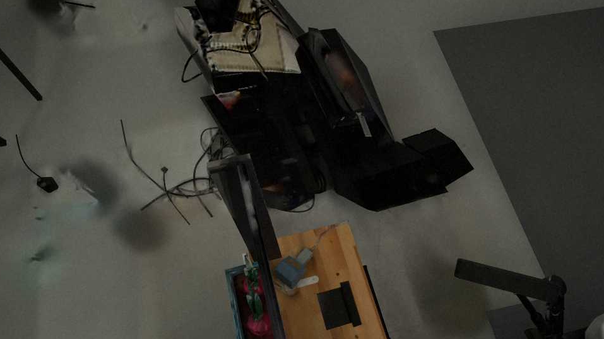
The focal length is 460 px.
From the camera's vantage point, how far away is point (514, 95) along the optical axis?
2.201m

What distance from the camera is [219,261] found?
1828 millimetres

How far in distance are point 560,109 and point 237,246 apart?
163.4 centimetres

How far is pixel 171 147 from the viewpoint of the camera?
2092mm

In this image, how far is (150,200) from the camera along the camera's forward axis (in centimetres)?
196.5

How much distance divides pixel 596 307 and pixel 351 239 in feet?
3.687

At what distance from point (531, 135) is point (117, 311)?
6.222 feet

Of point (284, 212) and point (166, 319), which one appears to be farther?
point (284, 212)

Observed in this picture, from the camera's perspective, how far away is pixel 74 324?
5.660 feet

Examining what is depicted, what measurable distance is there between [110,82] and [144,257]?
3.061ft

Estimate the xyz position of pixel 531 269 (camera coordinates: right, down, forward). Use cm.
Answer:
(90.2, 39.4, 178.2)

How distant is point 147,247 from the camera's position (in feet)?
6.113

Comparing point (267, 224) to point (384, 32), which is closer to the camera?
point (267, 224)

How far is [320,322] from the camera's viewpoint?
114.7cm

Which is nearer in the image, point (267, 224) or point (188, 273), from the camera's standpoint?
point (267, 224)

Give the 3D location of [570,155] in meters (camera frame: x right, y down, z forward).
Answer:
(1.209, -0.061, 2.028)

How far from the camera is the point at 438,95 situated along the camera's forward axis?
2211 millimetres
